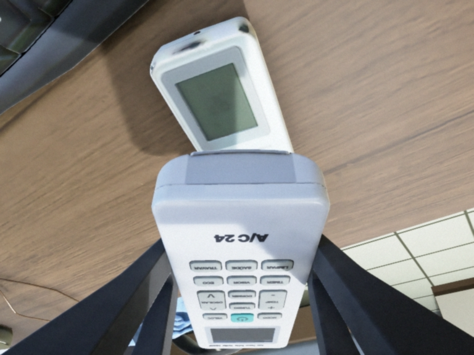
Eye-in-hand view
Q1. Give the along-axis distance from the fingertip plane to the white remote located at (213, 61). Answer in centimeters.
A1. Approx. 4.4 cm

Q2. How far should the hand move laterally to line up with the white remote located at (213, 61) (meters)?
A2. 0.011 m left

